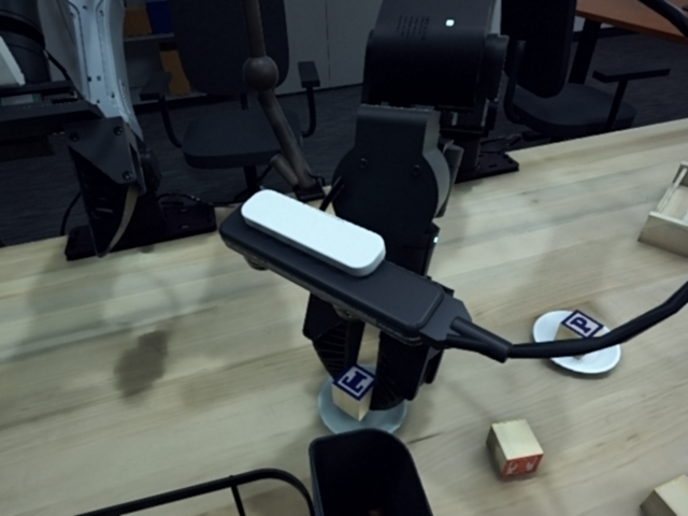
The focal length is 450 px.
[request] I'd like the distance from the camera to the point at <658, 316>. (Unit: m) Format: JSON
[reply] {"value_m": 0.163}
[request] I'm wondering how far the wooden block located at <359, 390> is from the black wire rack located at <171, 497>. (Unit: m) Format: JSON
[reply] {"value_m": 0.160}
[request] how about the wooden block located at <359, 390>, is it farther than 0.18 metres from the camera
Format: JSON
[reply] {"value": true}
